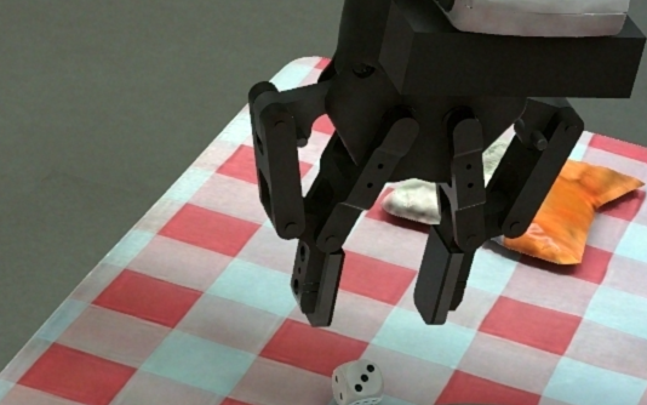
Operator: Of the two, the white die located at [362, 388] and the spot at [398, 214], which one is farther back?
Robot: spot at [398, 214]
Operator: Of the two, the spot at [493, 130] and the spot at [394, 220], which one is farther back?
Robot: spot at [394, 220]
Operator: Of the two, the spot at [578, 58] and the spot at [215, 300], which one is farther back?
Robot: spot at [215, 300]
Operator: Depth of the spot at [85, 335] from the viewer (mm)? Leave out the unit.
Robot: 1080
Operator: Tell me the distance between the camera and the spot at [359, 118]. Answer in mm. Leave out the unit.
Robot: 941
Operator: How far do you reckon the spot at [85, 335] is from the white die located at [362, 388] (mm)? Leave out the unit.
Robot: 128
